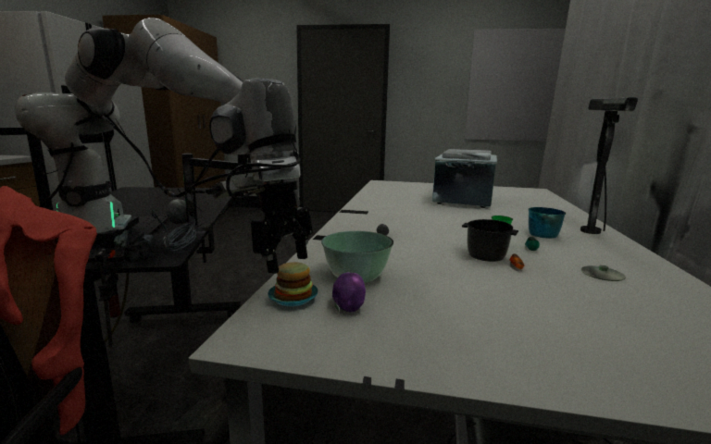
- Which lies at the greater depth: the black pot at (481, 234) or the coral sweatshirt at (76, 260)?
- the black pot
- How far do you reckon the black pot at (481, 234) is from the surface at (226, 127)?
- 654 mm
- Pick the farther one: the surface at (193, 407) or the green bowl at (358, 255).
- the surface at (193, 407)
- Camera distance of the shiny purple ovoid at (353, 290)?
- 712 mm
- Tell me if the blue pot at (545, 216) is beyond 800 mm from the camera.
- yep
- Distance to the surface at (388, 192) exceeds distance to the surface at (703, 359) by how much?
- 1325 mm
